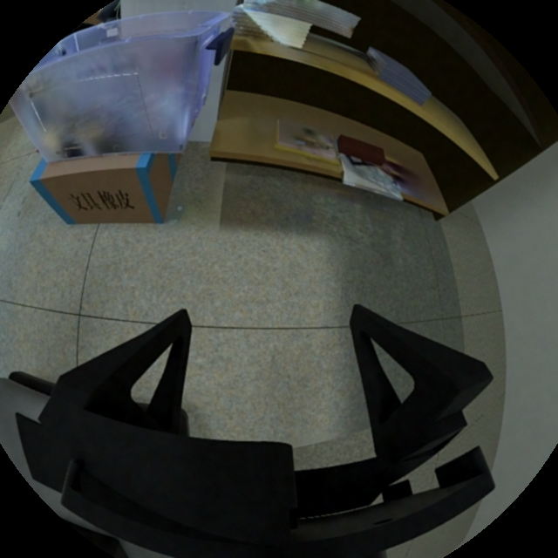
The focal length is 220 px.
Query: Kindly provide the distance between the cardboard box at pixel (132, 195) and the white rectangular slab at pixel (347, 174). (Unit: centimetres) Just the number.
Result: 57.8
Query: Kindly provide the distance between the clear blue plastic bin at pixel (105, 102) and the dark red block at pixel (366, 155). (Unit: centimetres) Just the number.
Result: 68.2
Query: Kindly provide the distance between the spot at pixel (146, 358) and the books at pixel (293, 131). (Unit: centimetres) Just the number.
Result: 71.6
